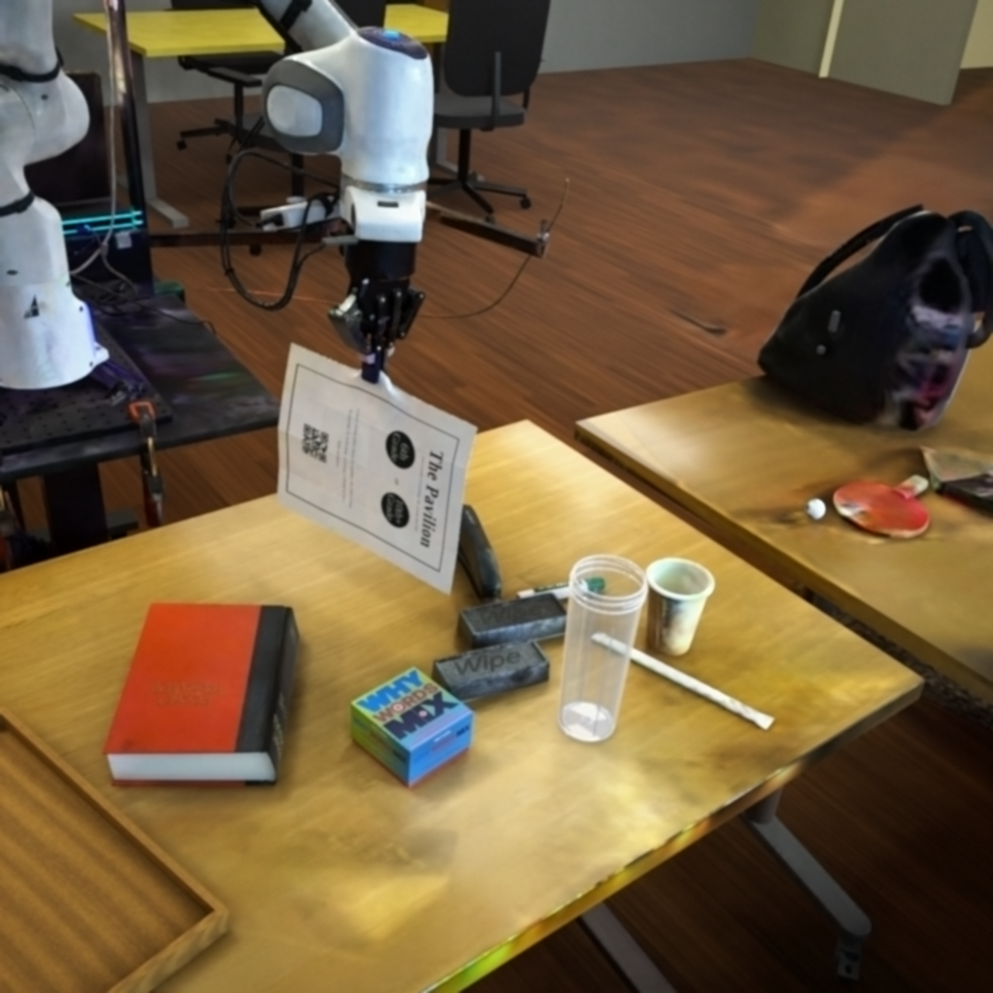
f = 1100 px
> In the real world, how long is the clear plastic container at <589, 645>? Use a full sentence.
Along its longest axis, the clear plastic container at <589, 645> measures 0.7ft.
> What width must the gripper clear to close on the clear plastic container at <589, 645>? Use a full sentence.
To fit around the clear plastic container at <589, 645>, the fingers should spread 0.2ft.
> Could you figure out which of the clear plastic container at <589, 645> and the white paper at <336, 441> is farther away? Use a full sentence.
Between the clear plastic container at <589, 645> and the white paper at <336, 441>, the object deeper in the scene is the white paper.
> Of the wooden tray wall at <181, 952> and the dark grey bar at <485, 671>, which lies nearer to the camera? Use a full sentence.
From the camera's viewpoint, the closer of the wooden tray wall at <181, 952> and the dark grey bar at <485, 671> is the wooden tray wall.
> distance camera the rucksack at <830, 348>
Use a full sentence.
The distance from the camera to the rucksack at <830, 348> is 6.0ft.
